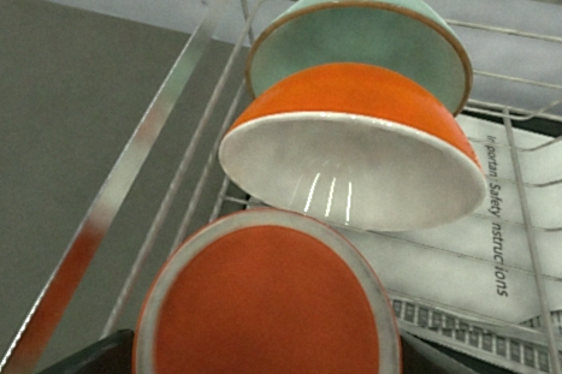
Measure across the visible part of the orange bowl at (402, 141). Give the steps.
Actual span ≈ 8.9 cm
Edges: (239, 116), (484, 175)
Span in pixels = √((484 − 239)² + (175 − 116)²) = 252 px
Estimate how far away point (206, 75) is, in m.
0.293
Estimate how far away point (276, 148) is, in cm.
18.8
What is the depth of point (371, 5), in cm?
12.2
